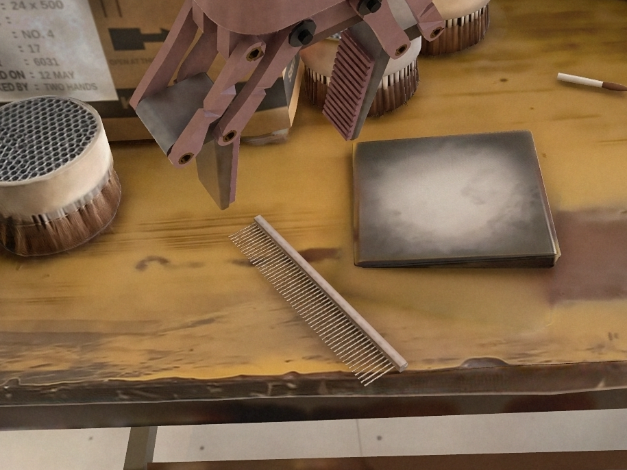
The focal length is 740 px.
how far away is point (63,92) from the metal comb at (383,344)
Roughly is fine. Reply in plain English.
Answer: Straight line: 26cm.
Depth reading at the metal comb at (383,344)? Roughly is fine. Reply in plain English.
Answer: It's 36cm away.
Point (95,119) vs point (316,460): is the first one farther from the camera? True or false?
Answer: false
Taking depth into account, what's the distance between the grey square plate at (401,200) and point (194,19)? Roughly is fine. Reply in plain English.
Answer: Looks like 21cm.
